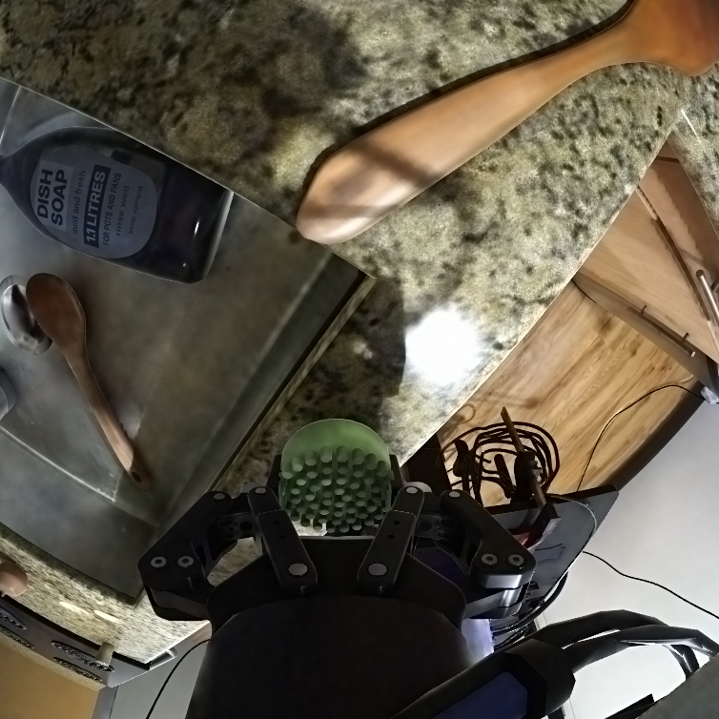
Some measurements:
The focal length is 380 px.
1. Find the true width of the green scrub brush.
around 5.5 centimetres
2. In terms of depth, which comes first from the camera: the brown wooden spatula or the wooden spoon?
the brown wooden spatula
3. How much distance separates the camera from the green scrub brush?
around 17.8 centimetres
